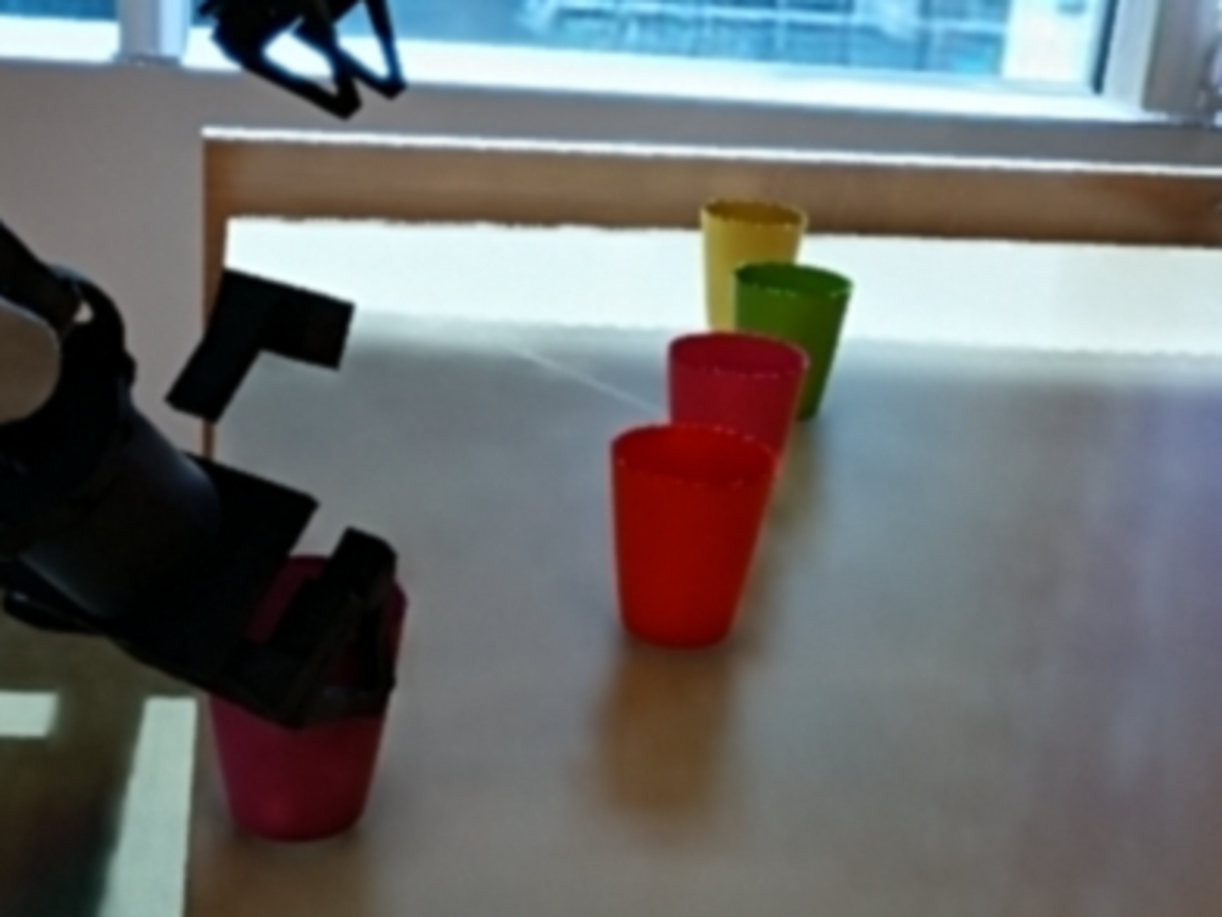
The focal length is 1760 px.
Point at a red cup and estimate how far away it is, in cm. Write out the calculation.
Location: (671, 556)
Edges: (693, 424), (693, 648)
Apparent span = 648 - 424 = 224 px
Real span: about 10.7 cm
Depth = focal length * real span / apparent span = 1760 * 10.7 / 224 = 84.1 cm
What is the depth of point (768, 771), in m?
0.715
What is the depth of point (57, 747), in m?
2.088
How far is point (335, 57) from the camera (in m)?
0.986
